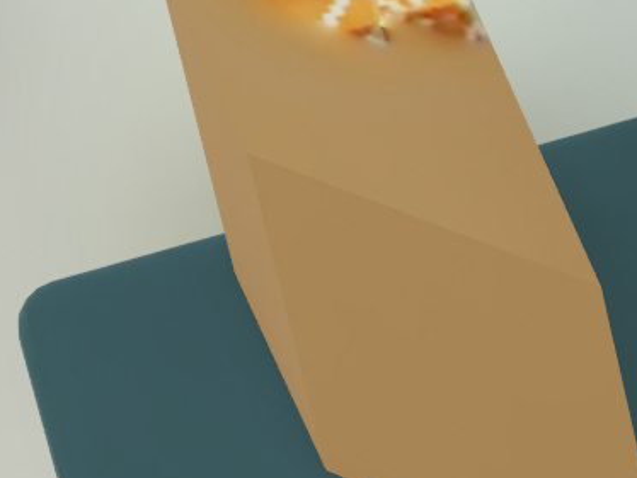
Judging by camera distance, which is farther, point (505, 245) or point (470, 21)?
point (470, 21)

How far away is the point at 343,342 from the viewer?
1043 millimetres

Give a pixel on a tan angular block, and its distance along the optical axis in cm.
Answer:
[472,245], 101.0 cm

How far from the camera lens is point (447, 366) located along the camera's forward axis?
40.49 inches

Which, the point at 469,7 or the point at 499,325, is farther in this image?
the point at 469,7

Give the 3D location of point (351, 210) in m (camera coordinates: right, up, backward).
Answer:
(0.019, 0.017, -1.025)

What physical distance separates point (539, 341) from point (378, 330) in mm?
93

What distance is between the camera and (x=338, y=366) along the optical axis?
1046mm

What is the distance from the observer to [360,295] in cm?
103.4

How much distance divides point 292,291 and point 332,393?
0.07 meters

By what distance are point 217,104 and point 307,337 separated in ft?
0.49

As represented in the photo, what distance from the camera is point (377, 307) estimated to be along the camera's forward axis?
103.2 centimetres

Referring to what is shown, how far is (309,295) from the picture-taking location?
41.03 inches

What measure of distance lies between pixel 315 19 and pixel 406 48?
5.8cm

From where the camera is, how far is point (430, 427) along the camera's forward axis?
103.9cm

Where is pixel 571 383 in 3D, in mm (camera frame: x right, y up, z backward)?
(143, -82, -1010)

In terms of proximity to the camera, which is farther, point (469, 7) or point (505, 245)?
point (469, 7)

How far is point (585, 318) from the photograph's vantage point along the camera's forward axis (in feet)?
3.28
